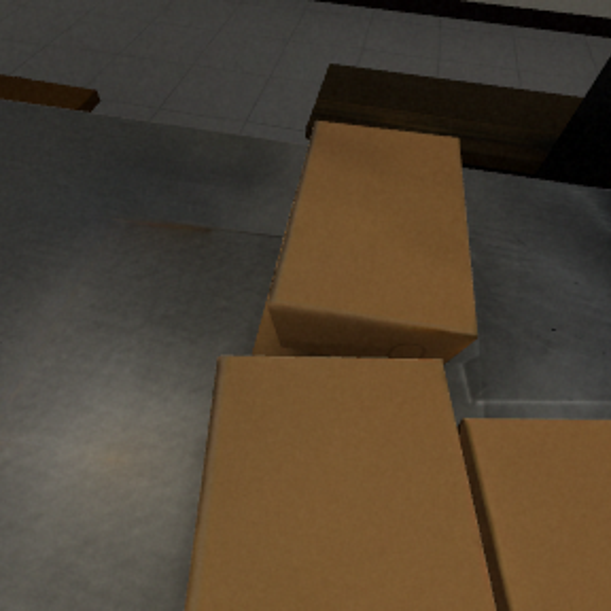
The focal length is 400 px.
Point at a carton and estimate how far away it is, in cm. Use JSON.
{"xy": [404, 274], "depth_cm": 18.5}
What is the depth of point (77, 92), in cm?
100.2
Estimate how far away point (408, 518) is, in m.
0.129
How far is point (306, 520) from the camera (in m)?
0.128
